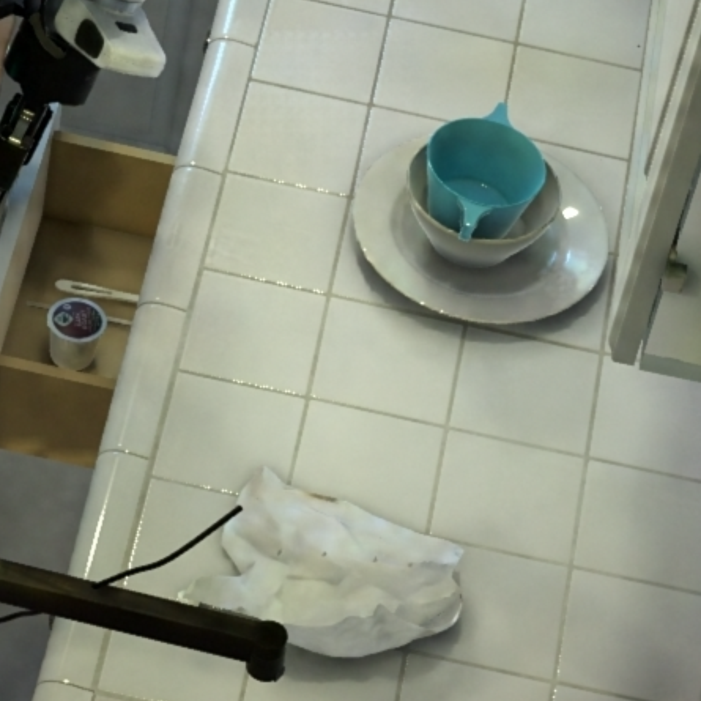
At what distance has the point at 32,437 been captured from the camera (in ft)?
9.888

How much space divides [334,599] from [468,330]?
31.8 cm

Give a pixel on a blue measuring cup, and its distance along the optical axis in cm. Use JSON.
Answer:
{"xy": [495, 156], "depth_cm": 296.6}

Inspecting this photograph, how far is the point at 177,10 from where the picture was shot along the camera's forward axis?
3927mm

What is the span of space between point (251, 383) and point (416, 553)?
8.61 inches

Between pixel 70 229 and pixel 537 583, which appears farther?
pixel 70 229

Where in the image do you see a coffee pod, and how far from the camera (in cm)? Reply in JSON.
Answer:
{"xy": [82, 318], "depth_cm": 306.4}

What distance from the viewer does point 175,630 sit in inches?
96.90

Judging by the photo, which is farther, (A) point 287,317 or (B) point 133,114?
(B) point 133,114

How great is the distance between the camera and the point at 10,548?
389.3 cm

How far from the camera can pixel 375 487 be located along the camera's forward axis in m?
2.806

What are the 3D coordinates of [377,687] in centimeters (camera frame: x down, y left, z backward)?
(24.6, -2.0, -268.1)

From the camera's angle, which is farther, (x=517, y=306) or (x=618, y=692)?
(x=517, y=306)

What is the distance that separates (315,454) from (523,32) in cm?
52.8

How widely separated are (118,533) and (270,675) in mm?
303

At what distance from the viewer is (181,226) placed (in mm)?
2954

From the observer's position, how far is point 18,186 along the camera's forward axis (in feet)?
10.009

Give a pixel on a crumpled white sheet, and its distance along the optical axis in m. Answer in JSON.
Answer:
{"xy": [344, 556], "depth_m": 2.714}

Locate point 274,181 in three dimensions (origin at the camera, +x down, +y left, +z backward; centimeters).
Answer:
(-13.8, 6.2, -300.6)

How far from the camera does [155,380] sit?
2.843m
